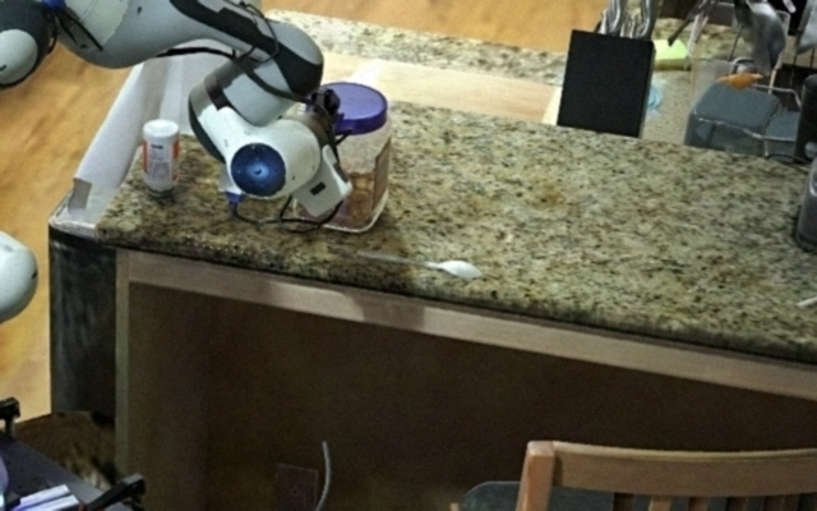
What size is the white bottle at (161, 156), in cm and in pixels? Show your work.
True size ≈ 9.9 cm
Opposite edges: (161, 120), (161, 191)
Size in pixels = 191 - 120 = 71 px
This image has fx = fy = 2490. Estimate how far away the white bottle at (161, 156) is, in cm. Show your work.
Distance = focal length × true size / size in pixels = 2490 × 9.9 / 71 = 347.2 cm
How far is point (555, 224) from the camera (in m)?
3.507
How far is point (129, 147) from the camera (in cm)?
360.4
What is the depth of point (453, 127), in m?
3.732
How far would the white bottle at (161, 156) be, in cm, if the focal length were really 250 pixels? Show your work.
Distance = focal length × true size / size in pixels = 250 × 9.9 / 71 = 34.9 cm
